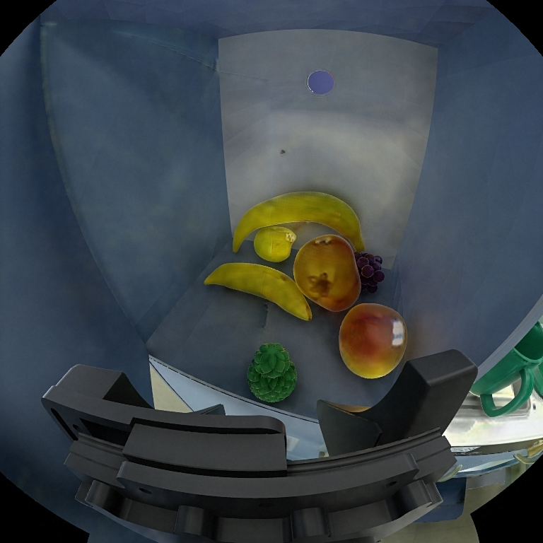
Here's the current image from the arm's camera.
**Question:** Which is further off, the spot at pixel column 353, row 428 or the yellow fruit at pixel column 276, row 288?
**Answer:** The yellow fruit at pixel column 276, row 288.

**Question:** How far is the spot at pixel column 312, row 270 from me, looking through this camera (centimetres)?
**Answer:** 23.1 centimetres.

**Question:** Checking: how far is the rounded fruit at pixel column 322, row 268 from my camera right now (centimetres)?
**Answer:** 22.7 centimetres.

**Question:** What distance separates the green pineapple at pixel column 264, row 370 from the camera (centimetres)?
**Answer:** 15.7 centimetres.

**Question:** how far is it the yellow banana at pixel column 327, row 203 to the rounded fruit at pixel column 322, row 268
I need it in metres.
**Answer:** 0.091 metres.

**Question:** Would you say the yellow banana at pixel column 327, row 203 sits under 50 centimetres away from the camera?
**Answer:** Yes.

